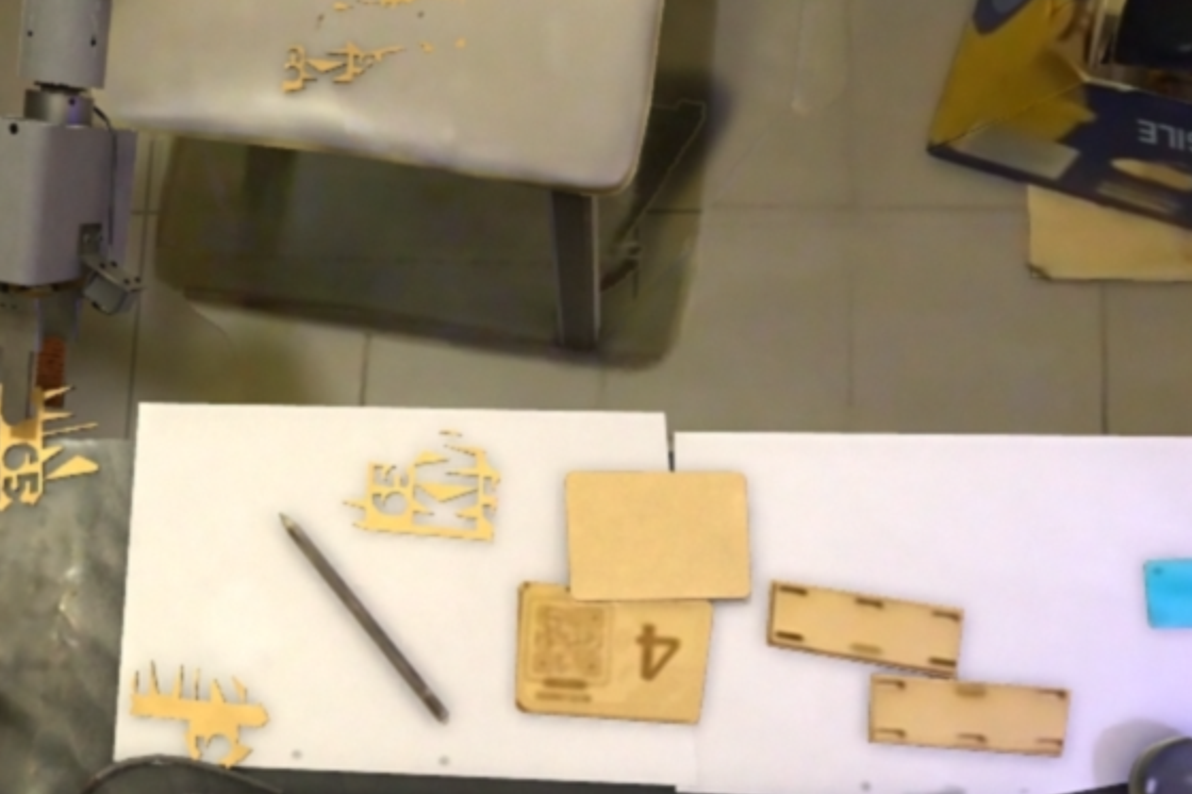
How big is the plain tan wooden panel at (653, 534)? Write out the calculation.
Physical size ≈ 9.6 cm
Opposite edges: (568, 536), (749, 533)
Apparent size = √((749 - 568)² + (536 - 533)²) = 181 px
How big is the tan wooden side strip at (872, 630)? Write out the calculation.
Physical size ≈ 9.9 cm
Opposite edges: (768, 614), (959, 644)
Apparent size = √((959 - 768)² + (644 - 614)²) = 193 px
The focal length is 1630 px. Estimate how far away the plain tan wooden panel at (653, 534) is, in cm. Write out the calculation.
Depth = focal length × physical size / apparent size = 1630 × 9.6 / 181 = 86.5 cm
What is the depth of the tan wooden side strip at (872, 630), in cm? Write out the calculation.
Depth = focal length × physical size / apparent size = 1630 × 9.9 / 193 = 83.6 cm
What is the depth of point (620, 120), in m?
1.267
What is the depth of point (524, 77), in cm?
127.4
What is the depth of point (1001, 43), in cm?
167.3
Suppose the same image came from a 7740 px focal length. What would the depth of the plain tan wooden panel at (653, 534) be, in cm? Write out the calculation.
Depth = focal length × physical size / apparent size = 7740 × 9.6 / 181 = 410.5 cm
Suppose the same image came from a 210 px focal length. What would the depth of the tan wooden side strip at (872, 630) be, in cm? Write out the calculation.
Depth = focal length × physical size / apparent size = 210 × 9.9 / 193 = 10.8 cm
